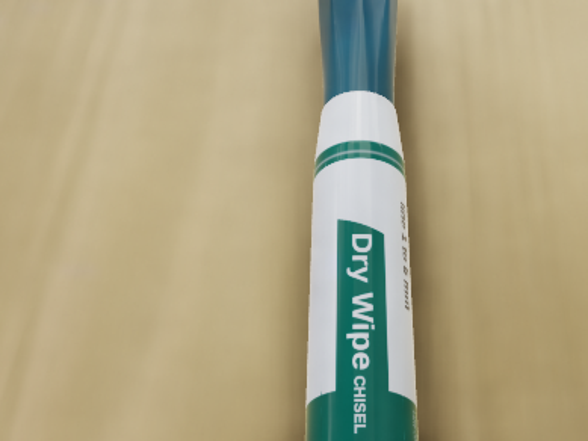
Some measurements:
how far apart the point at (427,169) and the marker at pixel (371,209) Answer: 0.033 m
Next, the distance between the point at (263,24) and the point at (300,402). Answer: 0.091 m
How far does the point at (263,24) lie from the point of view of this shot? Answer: 0.230 m
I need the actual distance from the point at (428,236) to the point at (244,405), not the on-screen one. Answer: 0.050 m
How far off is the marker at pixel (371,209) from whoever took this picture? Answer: 0.179 m
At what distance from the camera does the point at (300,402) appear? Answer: 0.182 m
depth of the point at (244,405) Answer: 0.183 m
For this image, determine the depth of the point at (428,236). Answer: 0.200 m
